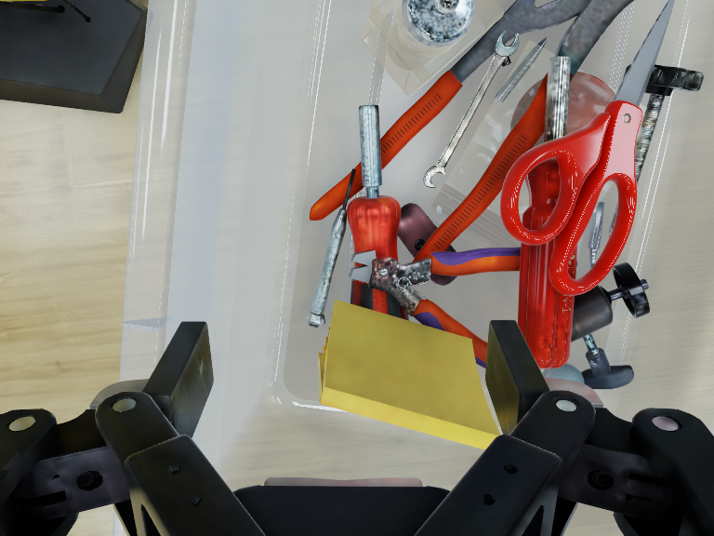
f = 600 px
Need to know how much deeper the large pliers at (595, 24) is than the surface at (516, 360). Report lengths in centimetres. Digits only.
15.3
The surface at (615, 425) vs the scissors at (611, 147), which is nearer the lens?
surface at (615, 425)
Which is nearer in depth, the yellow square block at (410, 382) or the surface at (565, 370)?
yellow square block at (410, 382)
